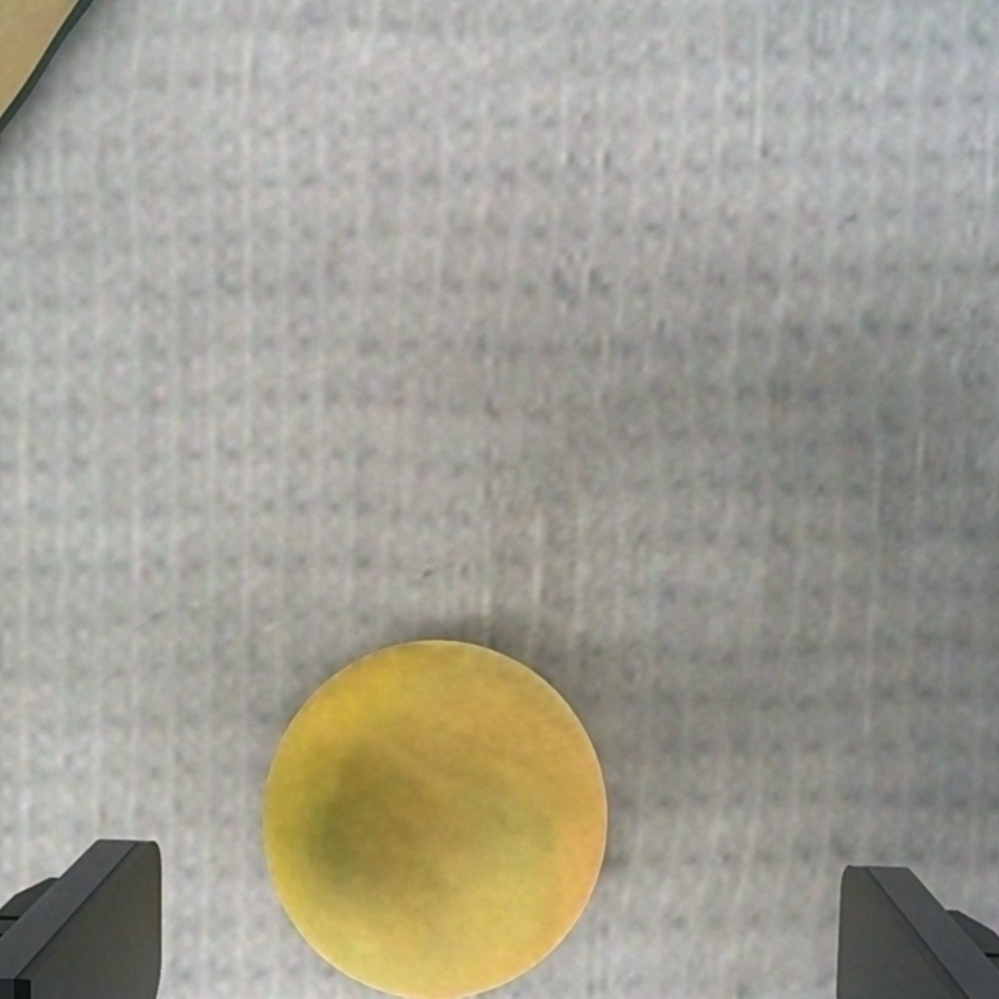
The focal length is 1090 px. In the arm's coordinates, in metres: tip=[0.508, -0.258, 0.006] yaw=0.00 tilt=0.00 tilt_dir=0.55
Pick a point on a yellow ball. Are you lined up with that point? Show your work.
Yellow ball: pixel (383, 808)
Where the gripper would land: (499, 819)
Offset right in the image ≈ -0.018 m
Offset up in the image ≈ 0.001 m
Image right, in the arm's axes = (cos(yaw), sin(yaw)) = (cos(0.00), sin(0.00)) = (1.000, 0.000)
Image up, in the arm's axes = (-sin(yaw), cos(yaw)) = (0.000, 1.000)
Move = offset right × image right + offset up × image up = -0.018 × (1.000, 0.000) + 0.001 × (0.000, 1.000) = (-0.018, 0.001) m
New position = tip + move = (0.508, -0.258) + (-0.018, 0.001) = (0.490, -0.257) m
Distance to move = √((-0.018)² + 0.001²) = 0.018 m
Lined up (within 0.02 m)? 0.018 < 0.02, so yes
